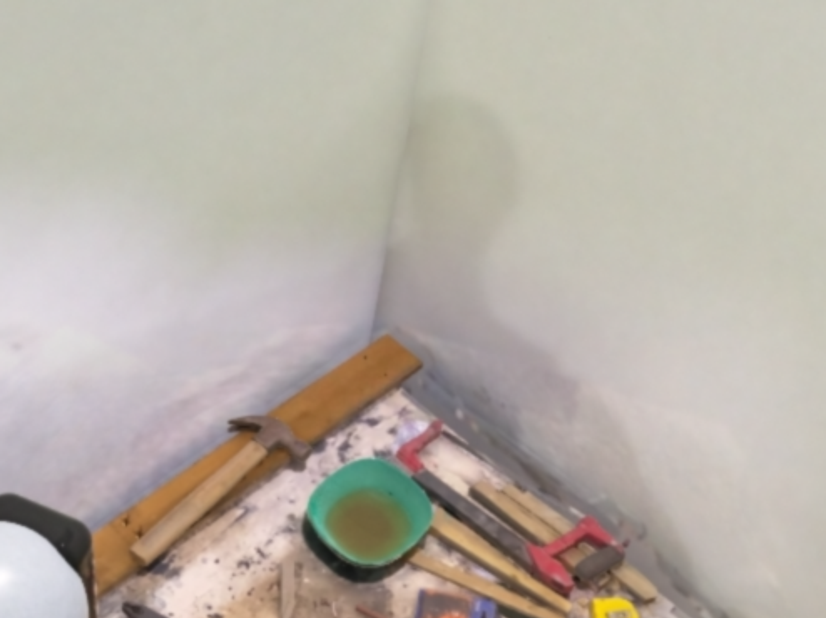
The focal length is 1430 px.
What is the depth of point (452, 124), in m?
1.995
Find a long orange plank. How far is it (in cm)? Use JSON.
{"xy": [320, 398], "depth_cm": 223.1}
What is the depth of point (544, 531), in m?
2.178
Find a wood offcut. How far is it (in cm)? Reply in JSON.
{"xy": [497, 505], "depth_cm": 219.1}
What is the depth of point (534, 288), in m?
2.078
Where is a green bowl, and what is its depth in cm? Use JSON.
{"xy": [350, 523], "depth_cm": 213.2}
